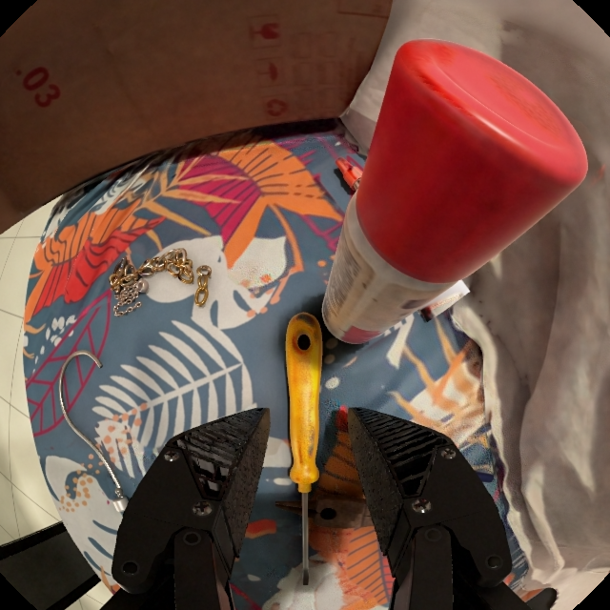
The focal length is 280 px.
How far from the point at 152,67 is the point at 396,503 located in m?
0.23

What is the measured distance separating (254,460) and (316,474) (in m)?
0.05

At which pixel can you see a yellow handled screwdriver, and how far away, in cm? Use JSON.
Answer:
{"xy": [302, 447], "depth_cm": 12.5}

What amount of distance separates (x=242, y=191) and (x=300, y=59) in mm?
101

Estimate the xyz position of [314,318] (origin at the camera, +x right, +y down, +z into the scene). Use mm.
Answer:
(5, 7, 144)

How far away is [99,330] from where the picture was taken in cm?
15.3

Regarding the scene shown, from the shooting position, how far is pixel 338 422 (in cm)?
14.2

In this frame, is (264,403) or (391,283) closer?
(391,283)

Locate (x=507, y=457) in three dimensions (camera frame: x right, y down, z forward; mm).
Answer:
(127, 96, 124)

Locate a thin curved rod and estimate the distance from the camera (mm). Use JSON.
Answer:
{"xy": [91, 354], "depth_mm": 146}

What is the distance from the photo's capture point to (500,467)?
4.91 inches

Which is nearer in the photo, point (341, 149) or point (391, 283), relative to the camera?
point (391, 283)

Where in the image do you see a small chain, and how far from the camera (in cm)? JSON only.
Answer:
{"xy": [133, 294], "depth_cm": 15.9}

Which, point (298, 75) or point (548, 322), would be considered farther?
point (298, 75)

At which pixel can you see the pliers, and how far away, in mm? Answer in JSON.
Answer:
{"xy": [349, 516], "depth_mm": 119}

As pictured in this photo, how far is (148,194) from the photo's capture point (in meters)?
0.18

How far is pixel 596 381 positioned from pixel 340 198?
186mm

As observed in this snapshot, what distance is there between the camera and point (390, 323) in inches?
3.95

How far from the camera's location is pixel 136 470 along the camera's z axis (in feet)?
0.42

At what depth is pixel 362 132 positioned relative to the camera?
181mm

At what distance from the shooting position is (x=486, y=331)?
0.480 ft
